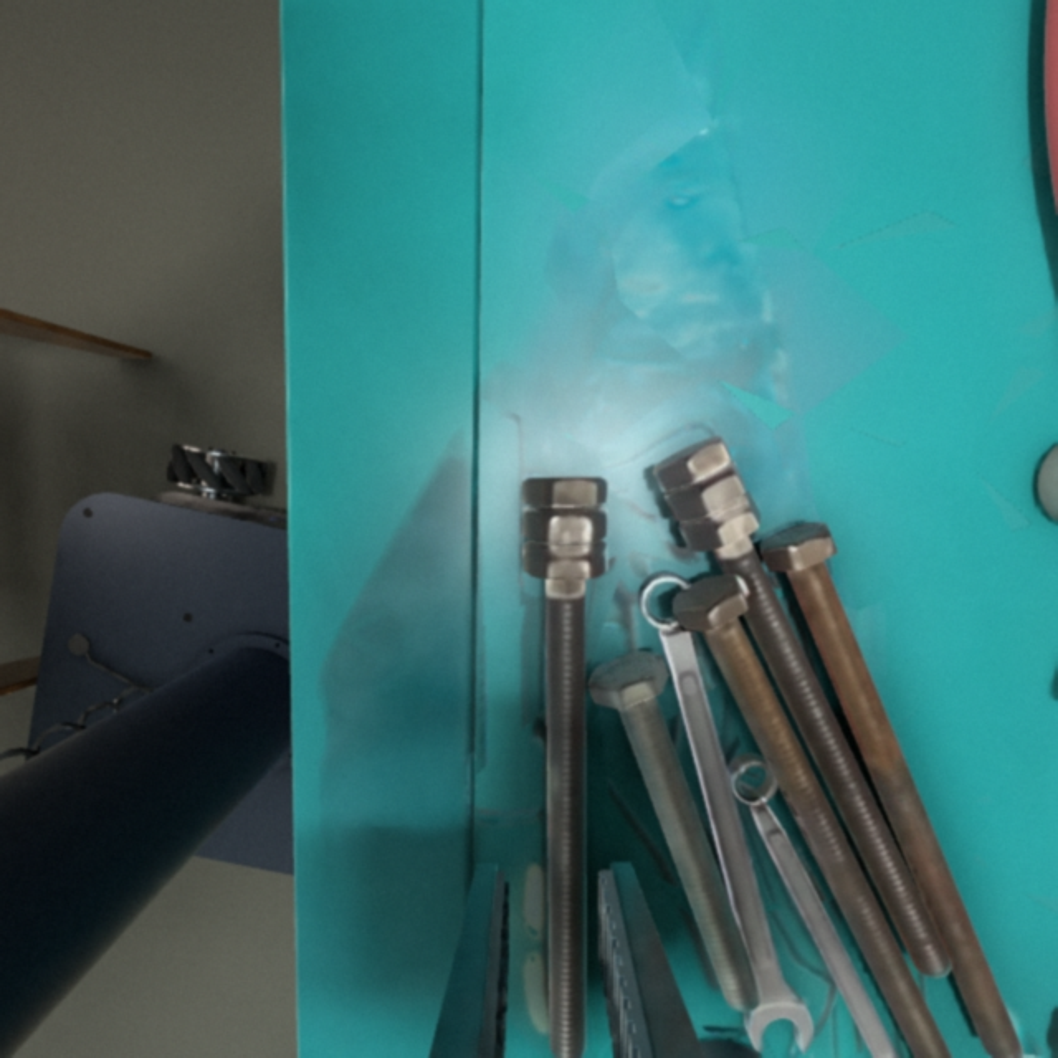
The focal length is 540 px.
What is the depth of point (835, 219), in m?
0.133
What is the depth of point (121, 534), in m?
0.717
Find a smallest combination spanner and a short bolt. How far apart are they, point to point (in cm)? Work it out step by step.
Smallest combination spanner: at (786, 857), depth ≈ 14.2 cm
Short bolt: at (670, 799), depth ≈ 13.2 cm
Difference in the image plane ≈ 3.9 cm
Depth difference = 14.2 - 13.2 = 1.0 cm
Distance = √(difference in the image plane² + depth difference²) = √(3.9² + 1.0²) = 4.0 cm
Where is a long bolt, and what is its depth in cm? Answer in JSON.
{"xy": [577, 501], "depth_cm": 12.1}
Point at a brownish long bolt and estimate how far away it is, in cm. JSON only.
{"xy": [710, 610], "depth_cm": 11.9}
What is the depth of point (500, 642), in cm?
14.1
